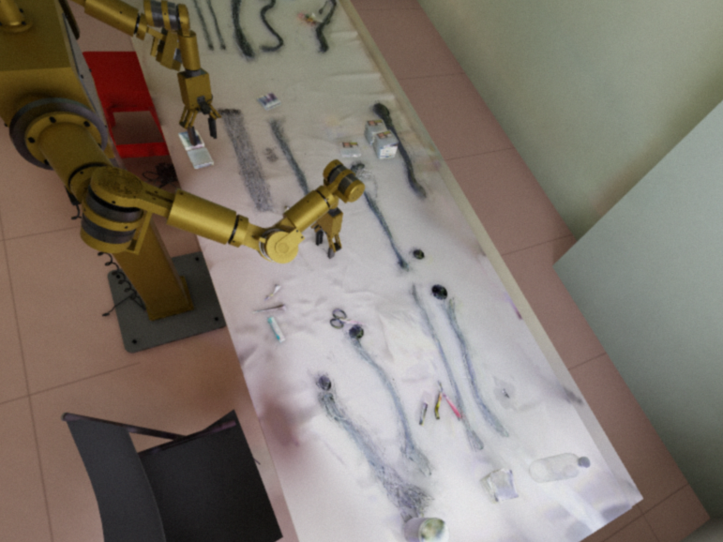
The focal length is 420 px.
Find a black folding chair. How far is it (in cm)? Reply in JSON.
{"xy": [214, 522], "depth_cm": 147.1}
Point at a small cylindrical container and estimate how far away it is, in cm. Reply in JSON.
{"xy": [422, 532], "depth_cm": 100.5}
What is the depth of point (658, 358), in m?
2.202
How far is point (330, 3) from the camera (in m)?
2.064
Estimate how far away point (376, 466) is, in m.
1.217
